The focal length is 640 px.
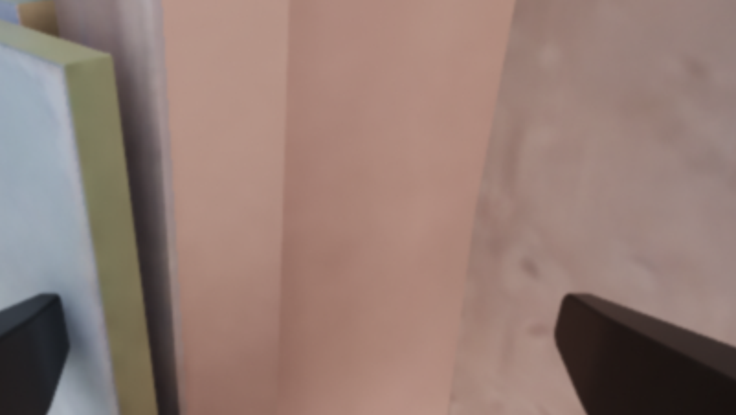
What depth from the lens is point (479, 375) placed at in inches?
11.20

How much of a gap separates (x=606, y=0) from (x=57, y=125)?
17.3 centimetres

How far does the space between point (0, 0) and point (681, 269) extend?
20.5 centimetres

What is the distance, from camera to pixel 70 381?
0.378 ft

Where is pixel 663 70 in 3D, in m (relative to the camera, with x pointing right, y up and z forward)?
(0.085, 0.040, 0.202)

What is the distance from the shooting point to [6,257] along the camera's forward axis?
0.117 meters

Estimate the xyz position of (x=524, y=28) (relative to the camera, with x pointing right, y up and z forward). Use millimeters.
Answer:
(51, 59, 222)

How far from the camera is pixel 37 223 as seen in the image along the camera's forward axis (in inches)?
3.93

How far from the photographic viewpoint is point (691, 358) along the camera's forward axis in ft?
0.289

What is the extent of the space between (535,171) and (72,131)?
0.603 ft

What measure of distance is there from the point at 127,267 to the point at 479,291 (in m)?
0.194

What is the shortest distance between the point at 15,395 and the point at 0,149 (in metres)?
0.040

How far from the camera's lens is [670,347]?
0.301 ft

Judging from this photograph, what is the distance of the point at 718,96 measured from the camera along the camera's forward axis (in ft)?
0.642

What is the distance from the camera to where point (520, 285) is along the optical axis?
25.7 cm

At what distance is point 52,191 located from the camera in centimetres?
9.2

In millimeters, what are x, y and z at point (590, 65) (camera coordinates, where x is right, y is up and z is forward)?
(69, 45, 213)
